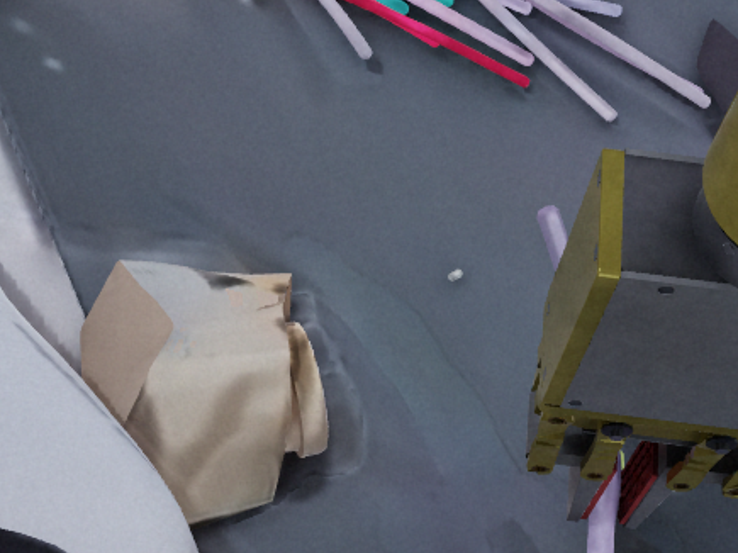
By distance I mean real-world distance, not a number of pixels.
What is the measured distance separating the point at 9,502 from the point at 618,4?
423mm

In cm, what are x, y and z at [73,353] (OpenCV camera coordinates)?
(-12.9, 3.4, 62.5)

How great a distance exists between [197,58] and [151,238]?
10.3 centimetres

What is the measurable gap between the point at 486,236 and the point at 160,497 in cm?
23.4

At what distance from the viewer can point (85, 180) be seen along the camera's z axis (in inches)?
26.59

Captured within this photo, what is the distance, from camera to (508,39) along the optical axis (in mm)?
725

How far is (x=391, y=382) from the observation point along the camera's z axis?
634mm

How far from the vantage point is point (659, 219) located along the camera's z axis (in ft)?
1.23

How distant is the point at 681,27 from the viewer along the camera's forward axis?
28.89 inches

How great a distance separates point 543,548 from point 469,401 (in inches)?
2.91

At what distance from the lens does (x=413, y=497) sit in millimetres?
610

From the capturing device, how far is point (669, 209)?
37.7 centimetres

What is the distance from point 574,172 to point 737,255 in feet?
1.10

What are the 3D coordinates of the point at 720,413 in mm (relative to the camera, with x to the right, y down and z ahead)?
(108, 42, 434)

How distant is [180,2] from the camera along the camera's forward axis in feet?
2.38

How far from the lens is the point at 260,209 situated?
67.2 centimetres

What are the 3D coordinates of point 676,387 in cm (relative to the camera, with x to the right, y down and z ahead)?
(9.1, 3.3, 42.1)

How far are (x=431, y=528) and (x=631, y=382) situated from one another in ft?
0.67
